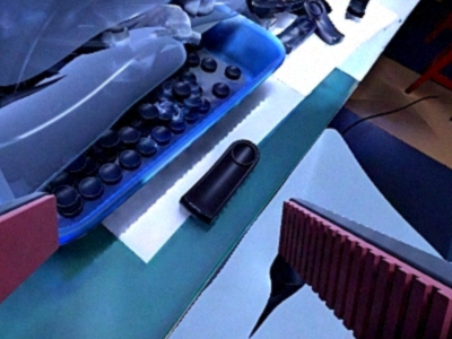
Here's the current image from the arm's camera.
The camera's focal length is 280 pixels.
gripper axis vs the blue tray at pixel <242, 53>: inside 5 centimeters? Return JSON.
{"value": false}
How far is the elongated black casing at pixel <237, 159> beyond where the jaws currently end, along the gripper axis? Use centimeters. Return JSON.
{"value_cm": 9.8}
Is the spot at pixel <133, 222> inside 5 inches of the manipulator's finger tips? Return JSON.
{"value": true}
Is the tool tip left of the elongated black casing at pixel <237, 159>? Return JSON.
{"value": true}
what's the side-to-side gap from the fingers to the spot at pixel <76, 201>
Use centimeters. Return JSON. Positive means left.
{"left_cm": 5.8}
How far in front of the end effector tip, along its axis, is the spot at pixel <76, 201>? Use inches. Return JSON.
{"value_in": 1.9}
